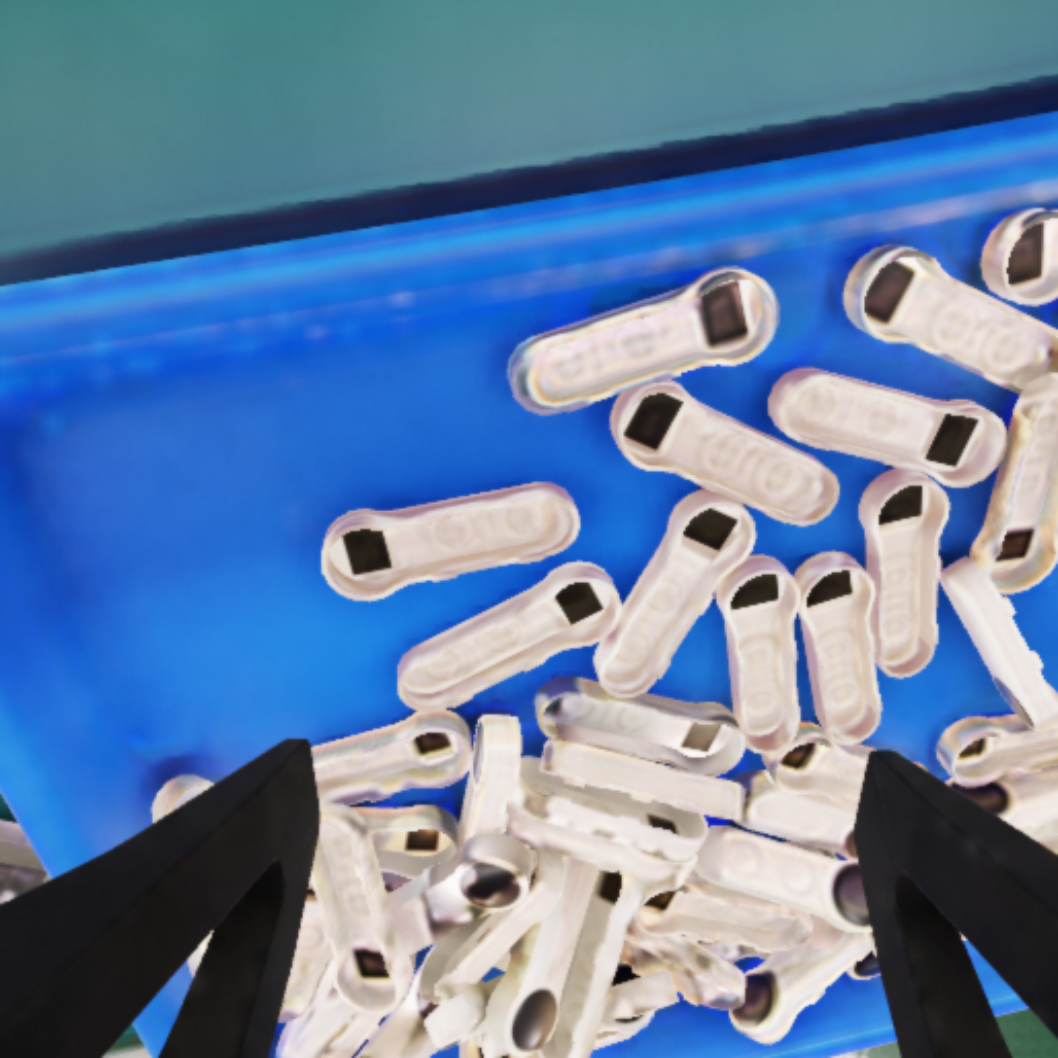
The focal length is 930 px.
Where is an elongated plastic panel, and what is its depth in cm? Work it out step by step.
Position in the image: (515, 525)
Edges: (321, 562), (580, 522)
Apparent size = sqrt((580 - 321)**2 + (562 - 522)**2) = 262 px
True size ~ 5.6 cm
Distance from the camera = focal length * true size / apparent size = 930 * 5.6 / 262 = 19.9 cm
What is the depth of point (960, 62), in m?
0.18
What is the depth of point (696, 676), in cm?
23.3
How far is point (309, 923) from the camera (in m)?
0.25
